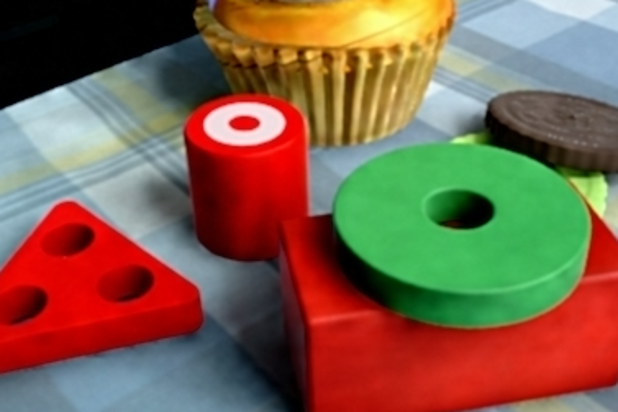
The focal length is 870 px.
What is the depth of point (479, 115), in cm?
24.9
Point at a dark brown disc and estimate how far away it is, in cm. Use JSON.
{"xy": [569, 130], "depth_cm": 21.7}
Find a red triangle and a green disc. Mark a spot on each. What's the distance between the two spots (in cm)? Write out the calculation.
Red triangle: pixel (164, 307), depth ~ 17.5 cm
Green disc: pixel (518, 210), depth ~ 15.0 cm
Difference in the image plane ~ 6.7 cm
Depth difference = 17.5 - 15.0 = 2.5 cm
Straight-line distance = sqrt(difference in the image plane**2 + depth difference**2) = sqrt(6.7**2 + 2.5**2) = 7.2 cm
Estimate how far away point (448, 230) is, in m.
0.15
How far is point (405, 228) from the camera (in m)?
0.15
